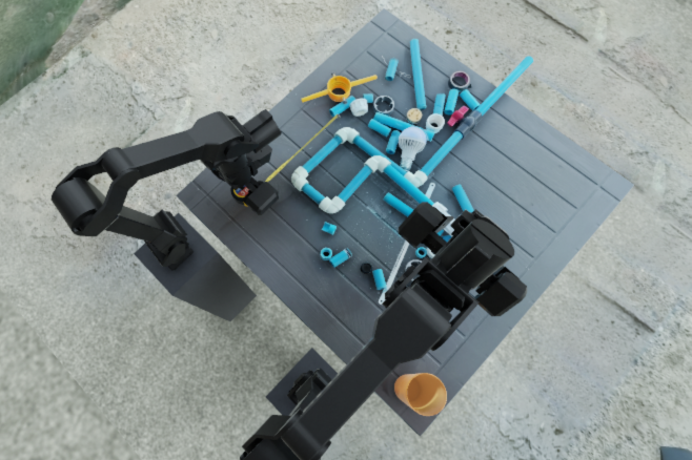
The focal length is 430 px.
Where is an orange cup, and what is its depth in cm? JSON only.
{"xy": [422, 392], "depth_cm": 85.9}
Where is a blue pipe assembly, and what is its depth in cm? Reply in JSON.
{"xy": [380, 161], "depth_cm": 96.9}
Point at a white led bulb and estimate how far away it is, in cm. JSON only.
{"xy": [407, 140], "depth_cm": 97.5}
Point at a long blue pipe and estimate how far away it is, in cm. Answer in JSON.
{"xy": [418, 71], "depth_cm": 106.4}
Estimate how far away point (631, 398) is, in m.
1.537
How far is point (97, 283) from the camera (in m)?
1.693
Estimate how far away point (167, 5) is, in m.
2.044
